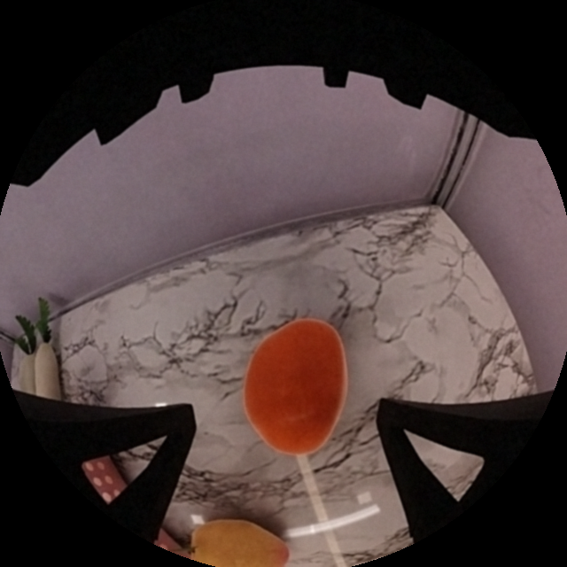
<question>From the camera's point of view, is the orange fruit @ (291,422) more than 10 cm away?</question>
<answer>No</answer>
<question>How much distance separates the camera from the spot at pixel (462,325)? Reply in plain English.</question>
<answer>Roughly 14.3 cm.</answer>
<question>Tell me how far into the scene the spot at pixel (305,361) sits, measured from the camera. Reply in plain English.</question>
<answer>It's about 8.2 cm away.</answer>
